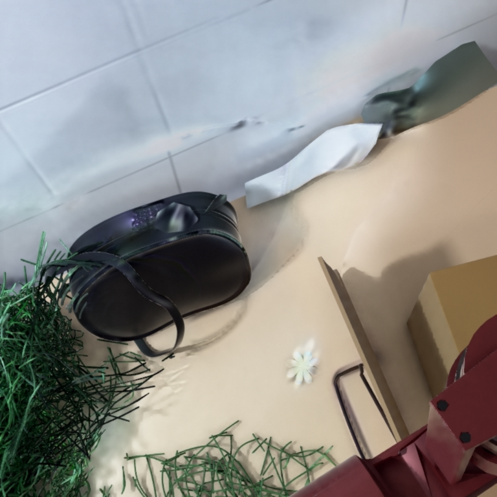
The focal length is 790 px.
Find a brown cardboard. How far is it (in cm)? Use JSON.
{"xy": [390, 406], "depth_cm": 76.3}
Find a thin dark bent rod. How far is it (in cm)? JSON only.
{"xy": [341, 374], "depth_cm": 92.0}
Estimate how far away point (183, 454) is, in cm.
89.9
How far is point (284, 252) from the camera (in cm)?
98.7
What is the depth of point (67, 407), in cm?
86.6
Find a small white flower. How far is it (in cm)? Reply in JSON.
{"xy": [298, 369], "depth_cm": 92.5}
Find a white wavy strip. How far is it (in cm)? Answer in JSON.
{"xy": [356, 142], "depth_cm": 99.0}
